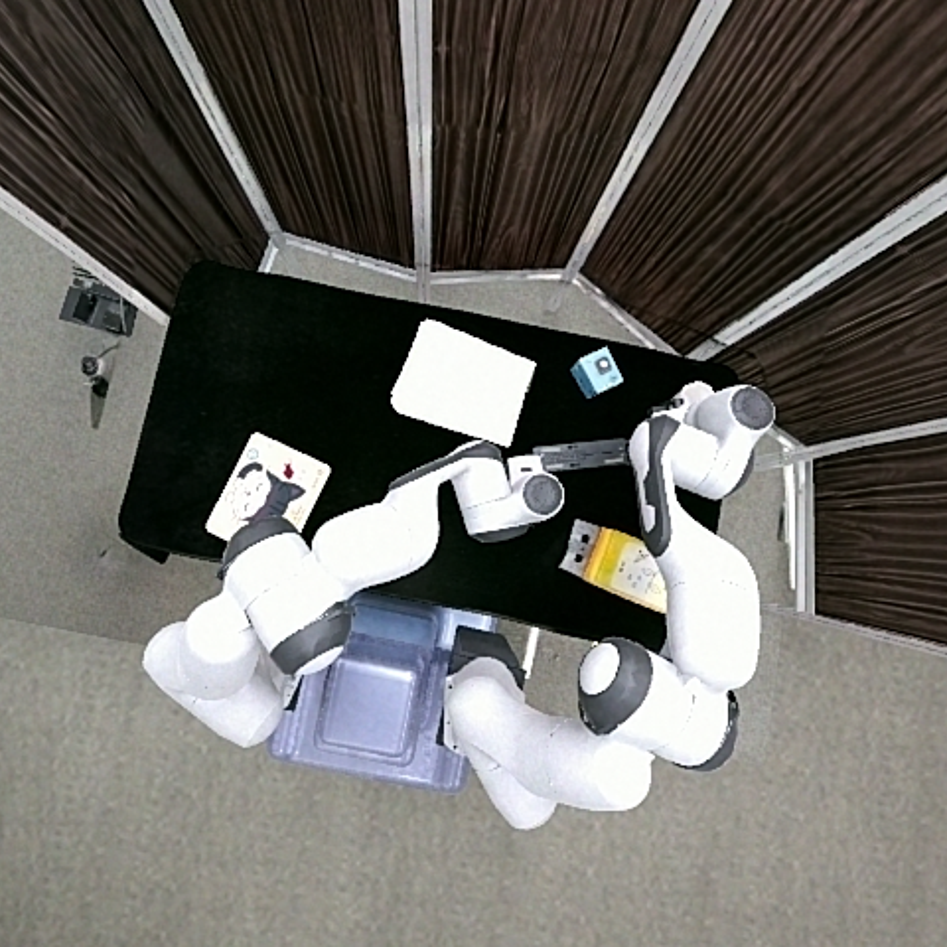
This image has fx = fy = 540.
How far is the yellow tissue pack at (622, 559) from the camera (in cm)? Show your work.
Real size: about 13.0 cm
Opposite edges: (610, 591), (632, 536)
Size in pixels = sqrt((632 - 610)^2 + (591 - 536)^2) = 59 px
Distance = focal length * real size / size in pixels = 540 * 13.0 / 59 = 119.0 cm
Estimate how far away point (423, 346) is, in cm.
131.4
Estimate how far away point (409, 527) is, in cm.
74.2
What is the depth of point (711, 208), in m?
1.235
